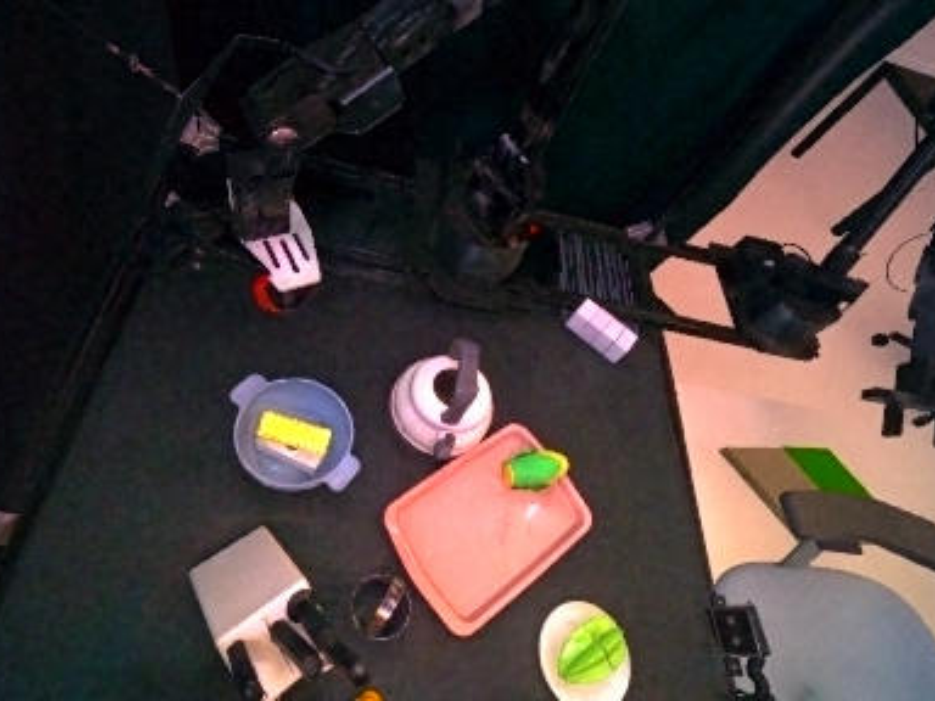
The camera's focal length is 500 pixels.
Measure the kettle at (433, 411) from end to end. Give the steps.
True size ≈ 12.1 cm
Edge pixels: (397, 433), (486, 381)
Size in the image = √((486 - 397)² + (433 - 381)²) = 103 px
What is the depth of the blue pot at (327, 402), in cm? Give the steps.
True size ≈ 12.4 cm
Edge pixels: (233, 433), (353, 433)
Size in the image = 353 - 233 = 120 px
Distance from the camera = focal length · true size / size in the image = 500 · 12.4 / 120 = 51.7 cm
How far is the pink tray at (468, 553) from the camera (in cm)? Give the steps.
True size ≈ 15.2 cm
Edge pixels: (441, 468), (531, 581)
Size in the image = √((531 - 441)² + (581 - 468)²) = 144 px
Distance from the camera = focal length · true size / size in the image = 500 · 15.2 / 144 = 52.8 cm
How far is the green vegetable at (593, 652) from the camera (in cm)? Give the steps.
True size ≈ 7.4 cm
Edge pixels: (565, 681), (618, 628)
Size in the image = √((618 - 565)² + (681 - 628)²) = 75 px
Distance from the camera = focal length · true size / size in the image = 500 · 7.4 / 75 = 49.3 cm
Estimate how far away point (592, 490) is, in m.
0.623
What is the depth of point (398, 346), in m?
0.663
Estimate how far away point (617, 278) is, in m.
0.829
